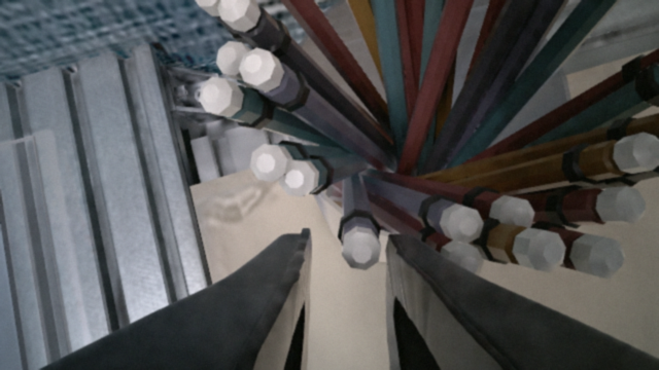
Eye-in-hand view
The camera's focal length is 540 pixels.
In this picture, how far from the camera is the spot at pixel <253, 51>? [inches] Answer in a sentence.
Its depth is about 3.7 in.
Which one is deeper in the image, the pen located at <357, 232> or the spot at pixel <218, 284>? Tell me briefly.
The pen located at <357, 232>, by depth.
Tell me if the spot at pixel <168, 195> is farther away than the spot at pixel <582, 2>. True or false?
True.
